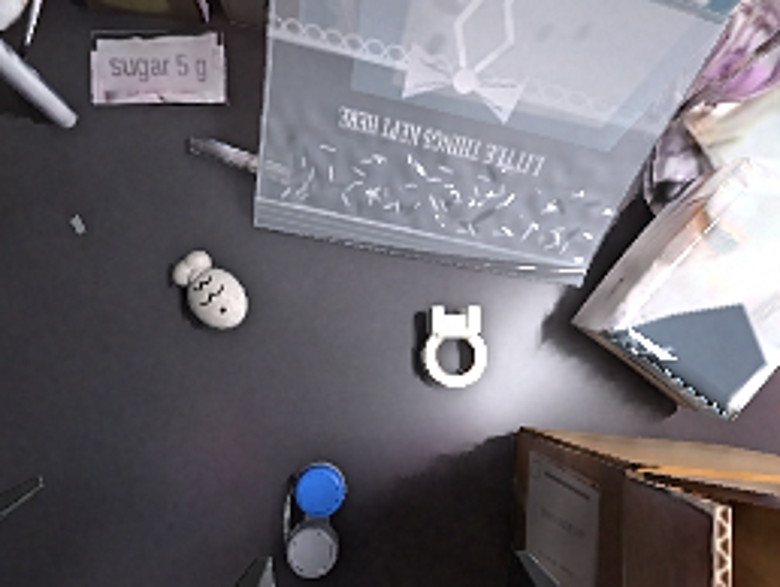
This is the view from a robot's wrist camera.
teleop check: sideways distance from claw to the off-white ring in centimetres?
5.0 cm to the right
Compute the up-down displacement of the point at (61,146) from the gripper's pointing axis in the gripper's own frame. Report lengths in centimetres.
7.6 cm up
Project the fingertip-to-off-white ring vector onto the approach axis: how long is it in centimetres?
around 19.1 cm
How much more forward travel do the fingers need to be level with the point at (61,146) in centimetres?
around 24.8 cm
Give me the side offset to the point at (61,146), measured from the fingertips. Report lengths in centimetres.
20.0 cm to the left
